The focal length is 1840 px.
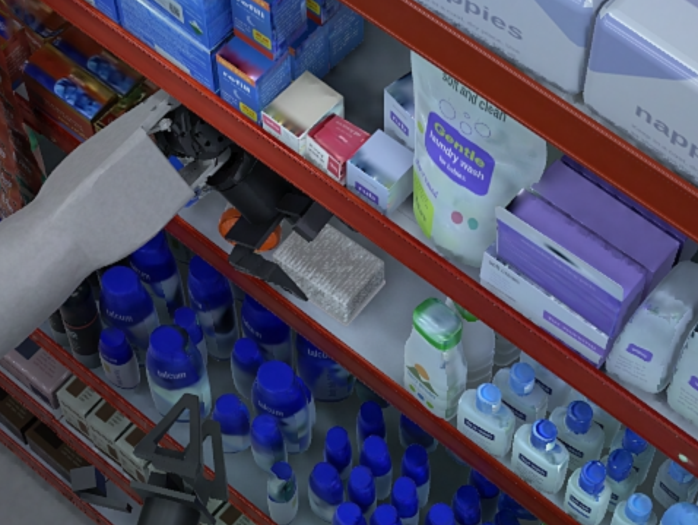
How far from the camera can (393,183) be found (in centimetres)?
158.1

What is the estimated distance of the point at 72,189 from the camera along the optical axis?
5.696ft

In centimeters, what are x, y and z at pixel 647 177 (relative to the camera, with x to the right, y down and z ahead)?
(20.6, -5.8, 126.4)

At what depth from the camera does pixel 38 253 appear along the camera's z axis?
5.688 ft

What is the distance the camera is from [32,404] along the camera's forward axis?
2.596 metres

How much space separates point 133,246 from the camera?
5.796 ft

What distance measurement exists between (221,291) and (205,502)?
0.417 metres

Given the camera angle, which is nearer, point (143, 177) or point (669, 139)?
point (669, 139)

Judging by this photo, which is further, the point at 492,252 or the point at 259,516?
the point at 259,516

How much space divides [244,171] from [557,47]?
23.55 inches

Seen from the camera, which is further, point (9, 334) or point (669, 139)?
point (9, 334)

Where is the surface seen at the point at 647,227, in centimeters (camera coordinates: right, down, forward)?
(23.7, -2.8, 145.6)

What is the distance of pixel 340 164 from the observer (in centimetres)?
159.8

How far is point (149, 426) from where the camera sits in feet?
7.274

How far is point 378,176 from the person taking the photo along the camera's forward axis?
1.585 meters

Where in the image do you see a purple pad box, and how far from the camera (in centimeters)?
(660, 255), 144.4 centimeters

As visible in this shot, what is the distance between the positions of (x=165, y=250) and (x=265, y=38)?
613 millimetres

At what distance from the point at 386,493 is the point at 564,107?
0.972m
